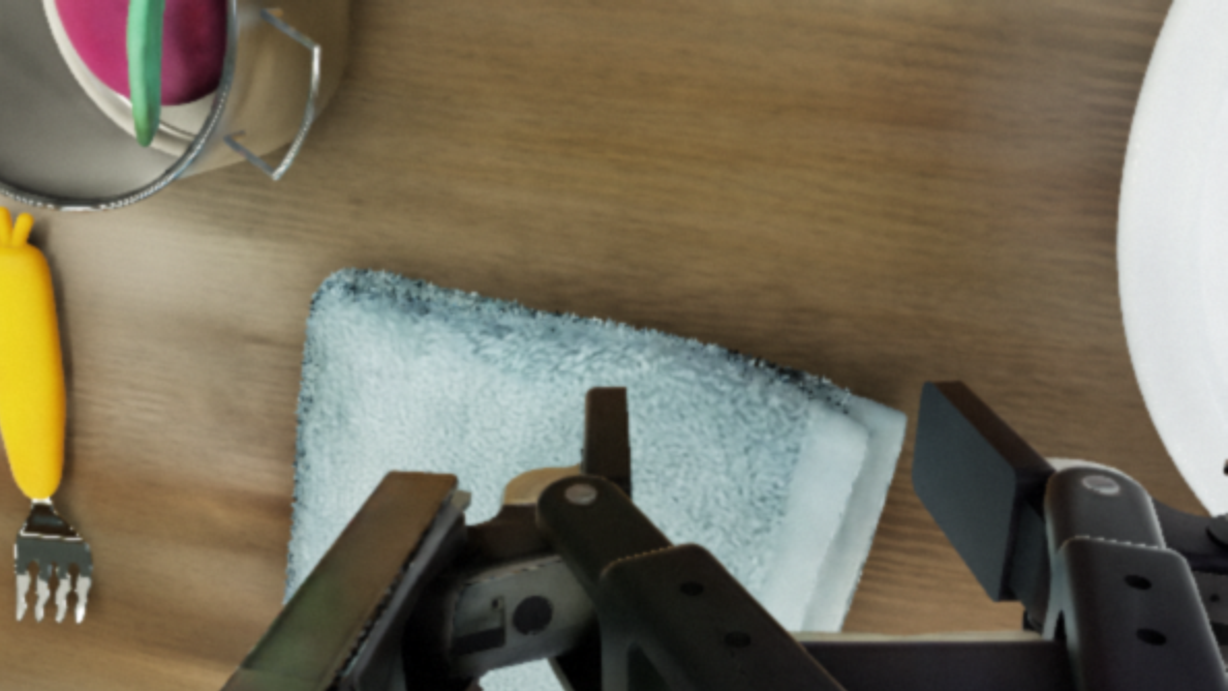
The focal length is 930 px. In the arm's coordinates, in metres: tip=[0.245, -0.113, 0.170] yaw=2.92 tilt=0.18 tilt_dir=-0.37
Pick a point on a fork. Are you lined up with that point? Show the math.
Fork: at (34, 456)
Spot straight below the gripper: (764, 290)
Gap right in the picture ≈ -0.235 m
Gap up in the picture ≈ -0.059 m
Picture right, in the arm's axes = (cos(yaw), sin(yaw)) = (cos(2.92), sin(2.92)) = (-0.976, 0.220)
Picture up, in the arm's axes = (-sin(yaw), cos(yaw)) = (-0.220, -0.976)
Move = gap right · picture right + gap up · picture up = -0.235 · (-0.976, 0.220) + (-0.059) · (-0.220, -0.976) = (0.242, 0.006) m
Target = tip + move = (0.245, -0.113) + (0.242, 0.006) = (0.487, -0.107) m
Distance to move = √(0.242² + 0.006²) = 0.242 m
Lined up (within 0.02 m)? 0.242 ≥ 0.02, so no
